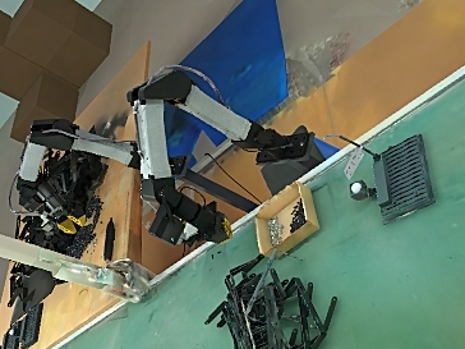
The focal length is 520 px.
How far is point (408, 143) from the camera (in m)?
1.15
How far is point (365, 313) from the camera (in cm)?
109.5
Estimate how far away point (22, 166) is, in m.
1.76
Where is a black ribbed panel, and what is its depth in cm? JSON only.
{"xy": [406, 161], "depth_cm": 113.5}
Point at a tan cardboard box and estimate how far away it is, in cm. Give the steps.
Position in the image: (286, 203)
Edges: (258, 239), (312, 200)
Size in the image = √((312 − 258)² + (239 − 200)²) = 67 px
Real size ≈ 17.5 cm
Distance from the camera = focal length × real size ÷ size in the image = 520 × 17.5 ÷ 67 = 135.8 cm
